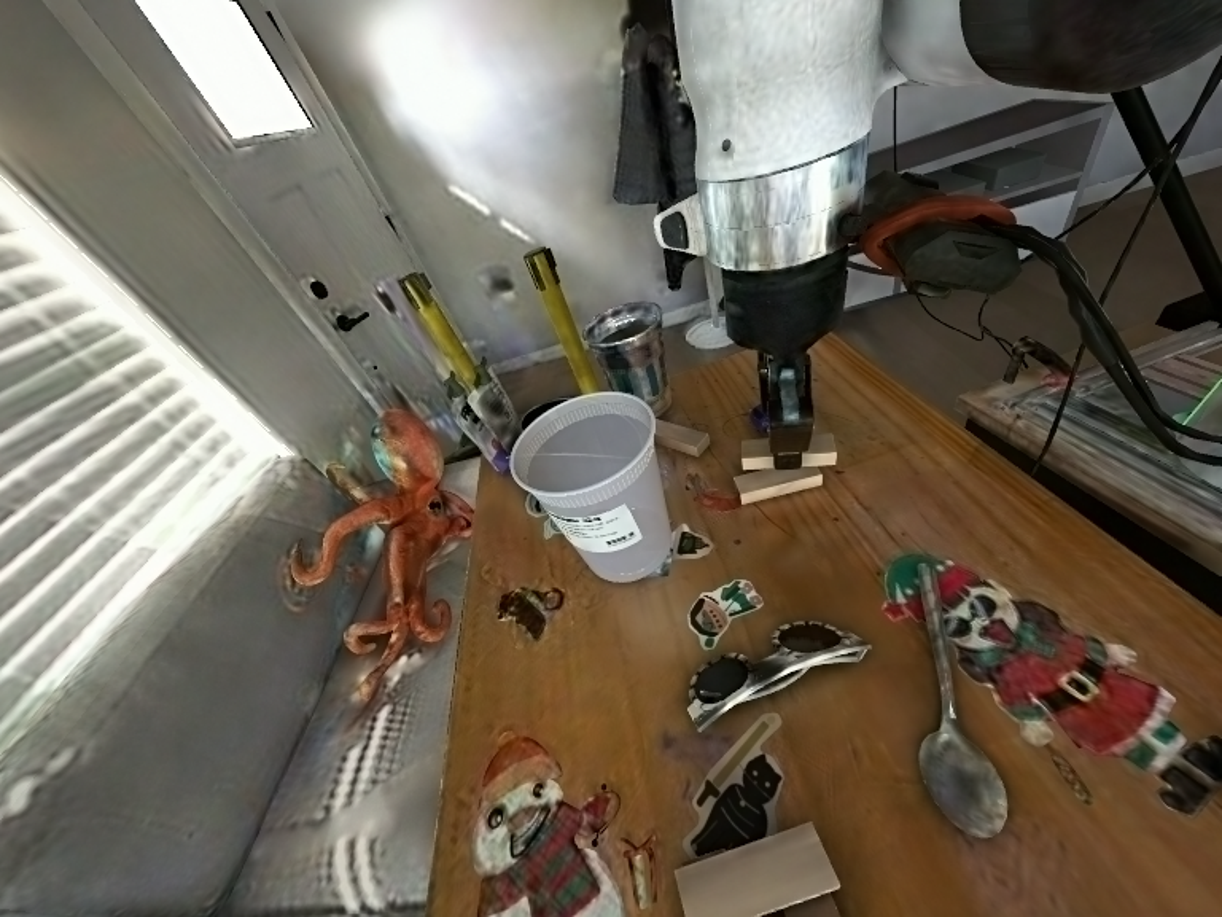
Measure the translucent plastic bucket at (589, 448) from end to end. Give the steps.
Physical span ≈ 16.2 cm
Opposite edges: (552, 408), (670, 547)
Apparent span = √((670 - 552)² + (547 - 408)²) = 182 px
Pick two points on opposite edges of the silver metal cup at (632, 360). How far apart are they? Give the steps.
Physical span ≈ 7.8 cm
Opposite edges: (598, 364), (665, 358)
Apparent span = √((665 - 598)² + (364 - 358)²) = 67 px
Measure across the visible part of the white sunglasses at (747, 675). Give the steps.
Physical span ≈ 11.8 cm
Opposite edges: (692, 700), (849, 630)
Apparent span = √((849 - 692)² + (700 - 630)²) = 172 px
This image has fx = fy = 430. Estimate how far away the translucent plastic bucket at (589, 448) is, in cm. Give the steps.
Distance from the camera = focal length × physical span / apparent span = 430 × 16.2 / 182 = 38.3 cm
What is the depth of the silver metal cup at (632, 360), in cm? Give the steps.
Distance from the camera = focal length × physical span / apparent span = 430 × 7.8 / 67 = 50.1 cm
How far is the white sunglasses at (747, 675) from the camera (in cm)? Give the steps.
Distance from the camera = focal length × physical span / apparent span = 430 × 11.8 / 172 = 29.5 cm
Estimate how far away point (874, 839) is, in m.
0.230
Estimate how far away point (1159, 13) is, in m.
0.126
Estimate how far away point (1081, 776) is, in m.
0.225
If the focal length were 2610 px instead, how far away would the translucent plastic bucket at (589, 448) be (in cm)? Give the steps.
Distance from the camera = focal length × physical span / apparent span = 2610 × 16.2 / 182 = 232.3 cm
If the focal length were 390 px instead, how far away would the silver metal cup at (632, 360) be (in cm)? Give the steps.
Distance from the camera = focal length × physical span / apparent span = 390 × 7.8 / 67 = 45.4 cm
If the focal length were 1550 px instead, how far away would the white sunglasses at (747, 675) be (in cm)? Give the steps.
Distance from the camera = focal length × physical span / apparent span = 1550 × 11.8 / 172 = 106.3 cm
